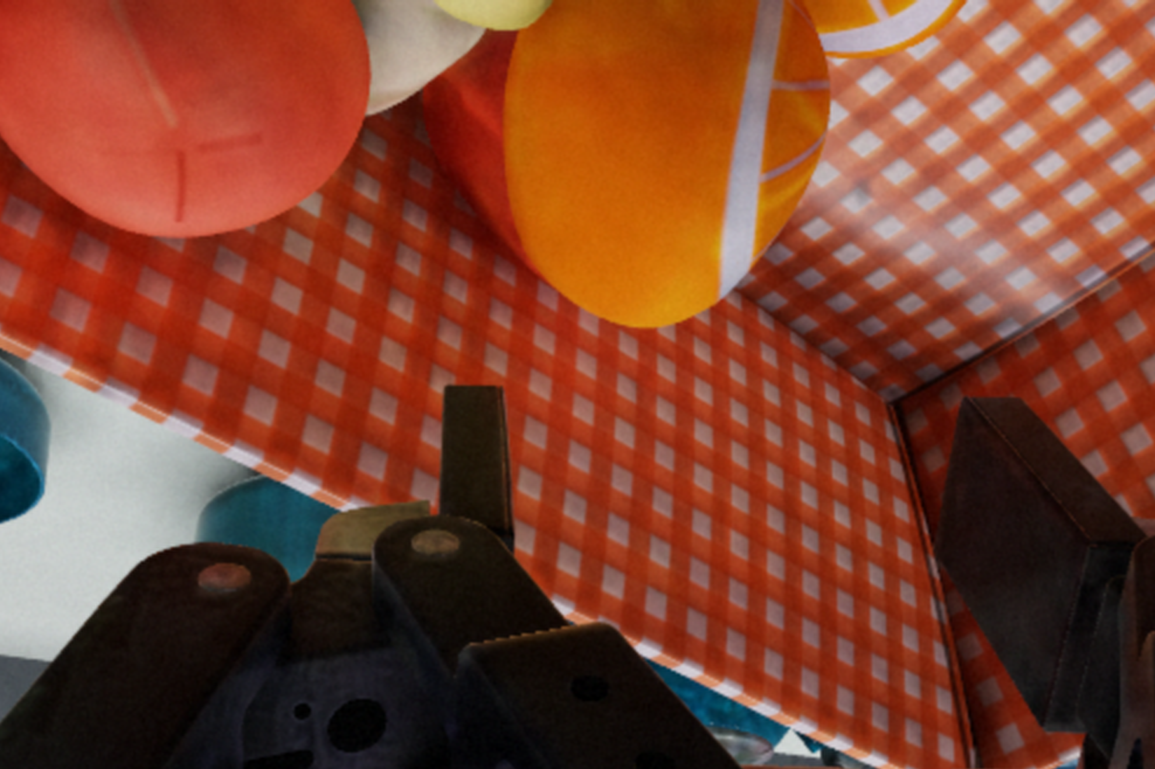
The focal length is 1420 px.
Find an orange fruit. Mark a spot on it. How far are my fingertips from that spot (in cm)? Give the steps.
Where the fingertips would meet: at (716, 454), depth ≈ 17.3 cm
Orange fruit: at (609, 129), depth ≈ 18.2 cm
Forward = object depth − fingertip depth = 18.2 − 17.3 = 0.9 cm
Right of the fingertips ≈ -1.2 cm
Down from the fingertips ≈ -4.2 cm
Total distance = √(forward² + right² + down²) = √(0.9² + (-1.2)² + (-4.2)²) = 4.5 cm
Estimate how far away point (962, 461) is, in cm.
16.4
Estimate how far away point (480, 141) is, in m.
0.238
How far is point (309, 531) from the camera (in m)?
0.508
